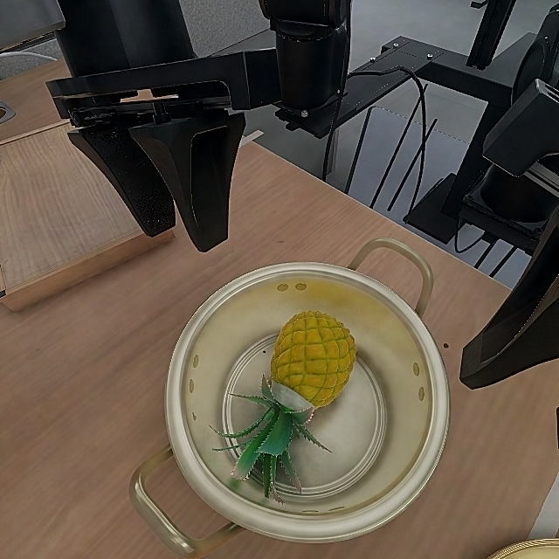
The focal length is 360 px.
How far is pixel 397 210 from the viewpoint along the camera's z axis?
39.85 inches

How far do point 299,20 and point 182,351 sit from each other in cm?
40.3

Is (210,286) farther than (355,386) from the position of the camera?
Yes

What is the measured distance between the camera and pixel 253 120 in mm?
1075

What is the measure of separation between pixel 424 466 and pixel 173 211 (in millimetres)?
209

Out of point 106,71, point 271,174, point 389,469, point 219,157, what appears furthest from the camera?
point 271,174

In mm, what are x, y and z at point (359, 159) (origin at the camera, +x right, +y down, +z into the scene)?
(256, -384, 1153)

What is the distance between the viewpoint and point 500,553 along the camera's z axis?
0.680 ft

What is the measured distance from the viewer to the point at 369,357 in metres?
0.285

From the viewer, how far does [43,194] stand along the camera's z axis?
390mm

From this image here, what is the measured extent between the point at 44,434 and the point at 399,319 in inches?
10.53

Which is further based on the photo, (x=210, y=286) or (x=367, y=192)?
(x=367, y=192)

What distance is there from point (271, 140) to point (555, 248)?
3.786ft

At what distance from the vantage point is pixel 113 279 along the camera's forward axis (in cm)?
34.7

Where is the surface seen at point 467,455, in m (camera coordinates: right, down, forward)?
(0.129, 0.120, 0.247)

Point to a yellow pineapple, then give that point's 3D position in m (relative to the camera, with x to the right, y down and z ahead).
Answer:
(293, 396), at (0.009, 0.075, 0.231)

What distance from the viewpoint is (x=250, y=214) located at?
39.3cm

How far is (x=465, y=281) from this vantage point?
1.085 ft
